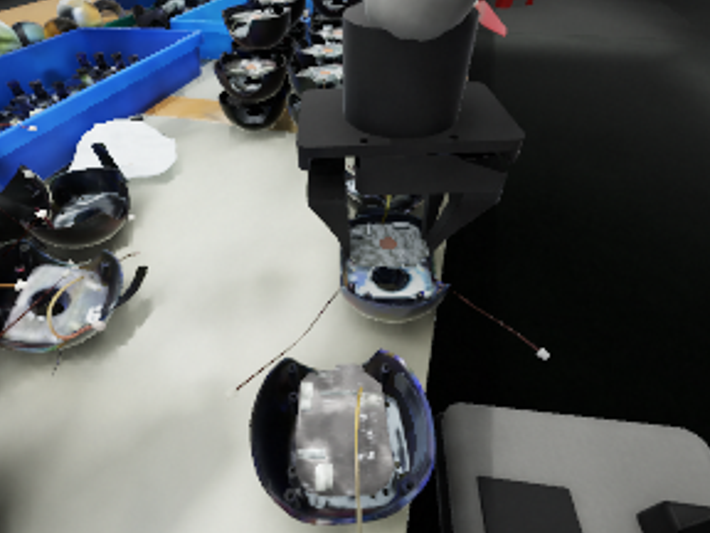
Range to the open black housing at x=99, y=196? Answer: 32.4 centimeters.
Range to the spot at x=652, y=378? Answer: 109.7 centimeters.
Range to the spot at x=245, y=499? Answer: 20.0 centimeters.
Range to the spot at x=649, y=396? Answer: 106.6 centimeters.
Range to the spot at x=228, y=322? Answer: 26.6 centimeters.
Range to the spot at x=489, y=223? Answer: 147.6 centimeters.
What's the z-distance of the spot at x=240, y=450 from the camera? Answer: 21.4 centimeters.
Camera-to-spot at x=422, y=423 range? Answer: 19.3 centimeters.
